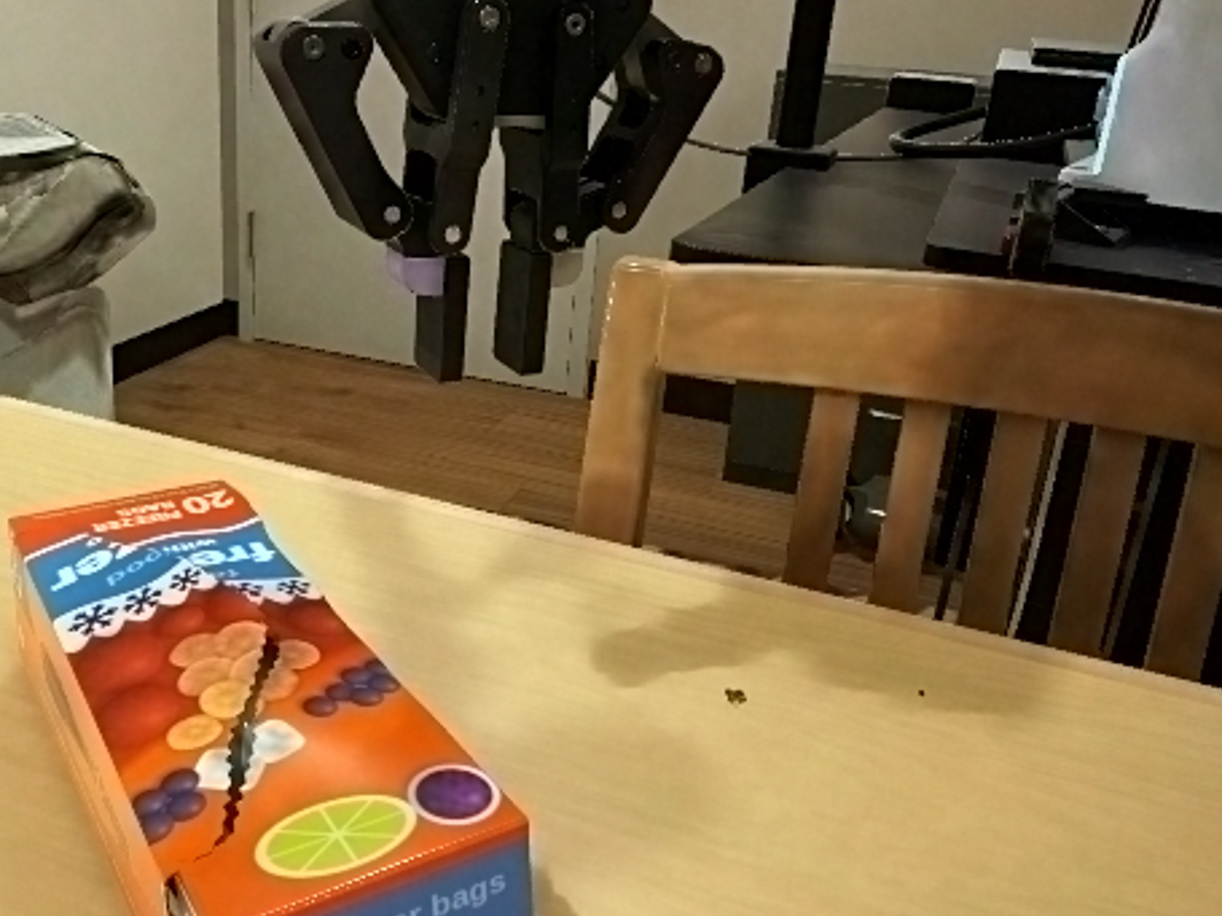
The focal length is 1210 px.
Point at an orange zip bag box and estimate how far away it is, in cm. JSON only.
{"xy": [347, 785], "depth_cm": 28.3}
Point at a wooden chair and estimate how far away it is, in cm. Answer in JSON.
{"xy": [745, 321], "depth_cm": 61.8}
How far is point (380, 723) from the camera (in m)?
0.31
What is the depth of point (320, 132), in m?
0.30
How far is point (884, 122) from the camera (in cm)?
144.3
